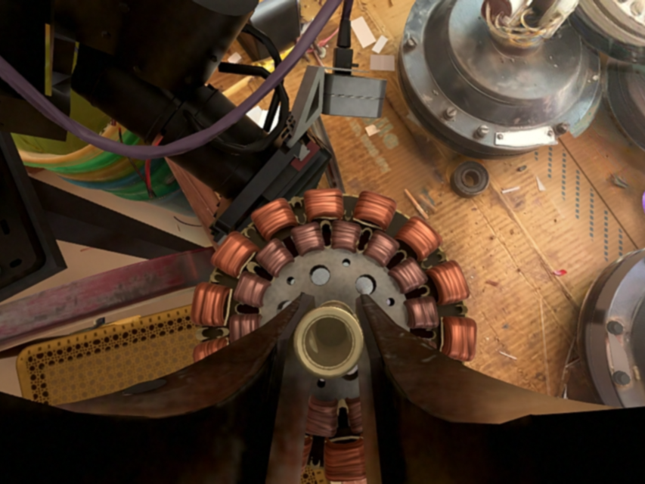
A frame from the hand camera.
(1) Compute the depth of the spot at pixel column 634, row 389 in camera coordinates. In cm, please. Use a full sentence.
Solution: As far as I can tell, the spot at pixel column 634, row 389 is 23.7cm from the camera.
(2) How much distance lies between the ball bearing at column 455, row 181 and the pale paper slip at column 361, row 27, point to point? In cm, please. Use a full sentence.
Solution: The distance separating the ball bearing at column 455, row 181 and the pale paper slip at column 361, row 27 is roughly 20.0cm.
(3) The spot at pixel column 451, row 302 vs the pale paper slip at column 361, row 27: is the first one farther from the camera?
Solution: No
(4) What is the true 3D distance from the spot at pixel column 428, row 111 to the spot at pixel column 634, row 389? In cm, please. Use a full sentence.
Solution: The Euclidean distance from the spot at pixel column 428, row 111 to the spot at pixel column 634, row 389 measures 27.4cm.
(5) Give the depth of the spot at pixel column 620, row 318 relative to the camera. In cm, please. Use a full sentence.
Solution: The camera sees the spot at pixel column 620, row 318 at a depth of 24.5cm.
